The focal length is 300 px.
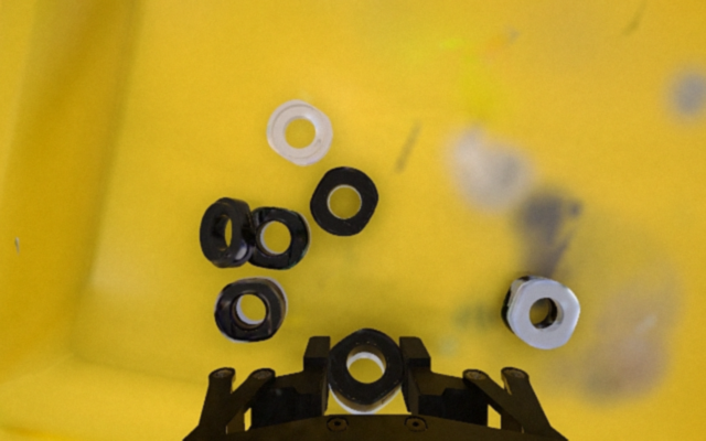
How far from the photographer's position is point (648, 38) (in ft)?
0.419

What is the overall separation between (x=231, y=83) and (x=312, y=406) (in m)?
0.126

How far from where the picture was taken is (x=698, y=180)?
128 mm

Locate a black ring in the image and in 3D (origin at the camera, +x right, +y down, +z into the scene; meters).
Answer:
(237, 208), at (-0.043, -0.004, 0.112)

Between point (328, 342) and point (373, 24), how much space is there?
0.426 ft

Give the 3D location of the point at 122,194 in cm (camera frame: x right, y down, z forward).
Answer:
(-9.9, -1.1, 13.0)

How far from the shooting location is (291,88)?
0.424ft

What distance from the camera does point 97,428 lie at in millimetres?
108

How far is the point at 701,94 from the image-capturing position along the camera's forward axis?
0.419 feet

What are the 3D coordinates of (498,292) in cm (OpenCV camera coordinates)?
(6.2, 3.1, 12.9)

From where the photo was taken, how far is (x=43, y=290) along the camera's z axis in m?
0.119

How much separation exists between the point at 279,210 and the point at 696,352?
18.4cm

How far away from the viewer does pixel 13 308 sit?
0.366 feet

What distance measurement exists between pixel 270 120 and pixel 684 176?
0.175 metres

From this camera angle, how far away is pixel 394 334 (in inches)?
5.11

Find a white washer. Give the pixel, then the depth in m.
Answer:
(278,126), 0.125 m
